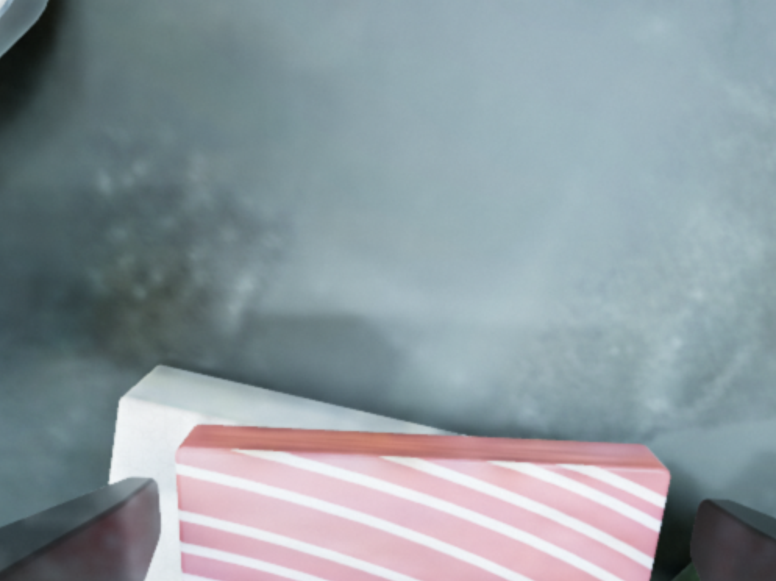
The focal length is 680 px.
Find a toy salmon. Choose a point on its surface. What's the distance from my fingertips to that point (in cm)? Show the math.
Where the fingertips would meet: pixel (428, 520), depth: about 11.0 cm
Toy salmon: pixel (541, 545), depth: about 10.7 cm
Forward = object depth - fingertip depth = 10.7 - 11.0 = -0.3 cm
Right of the fingertips: about 1.8 cm
Down from the fingertips: about 0.4 cm
Distance = sqrt(forward^2 + right^2 + down^2) = sqrt((-0.3)^2 + 1.8^2 + 0.4^2) = 1.9 cm
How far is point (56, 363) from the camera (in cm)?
13.0
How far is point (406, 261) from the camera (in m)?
0.124
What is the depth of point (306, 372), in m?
0.131
